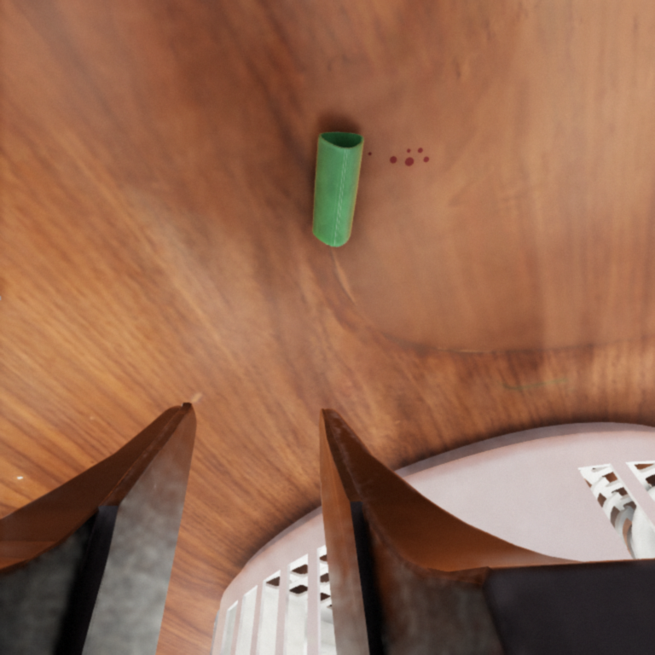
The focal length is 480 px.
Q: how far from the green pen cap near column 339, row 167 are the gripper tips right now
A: 71 millimetres
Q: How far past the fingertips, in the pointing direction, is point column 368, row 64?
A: 55 millimetres
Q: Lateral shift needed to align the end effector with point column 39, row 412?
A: Left 96 millimetres
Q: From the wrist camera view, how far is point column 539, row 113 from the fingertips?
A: 118 millimetres
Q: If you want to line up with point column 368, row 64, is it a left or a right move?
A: Right
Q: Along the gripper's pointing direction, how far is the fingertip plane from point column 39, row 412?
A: 34 millimetres
